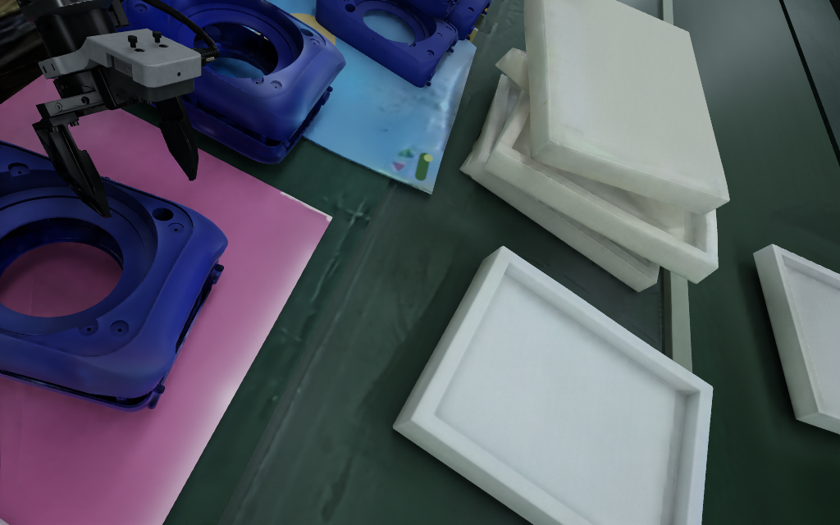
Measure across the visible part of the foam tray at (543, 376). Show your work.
Real span ≈ 35.4 cm
Edge pixels: (443, 334), (702, 509)
Apparent span = √((702 - 443)² + (509 - 334)²) = 313 px
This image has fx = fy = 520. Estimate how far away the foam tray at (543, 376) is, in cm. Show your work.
Distance from the camera = focal length · real span / apparent span = 520 · 35.4 / 313 = 58.8 cm
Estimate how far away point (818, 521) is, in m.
0.738
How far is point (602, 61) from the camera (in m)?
0.763
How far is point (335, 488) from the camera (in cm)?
51.1
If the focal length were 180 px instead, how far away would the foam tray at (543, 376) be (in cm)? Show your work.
Distance from the camera = focal length · real span / apparent span = 180 · 35.4 / 313 = 20.4 cm
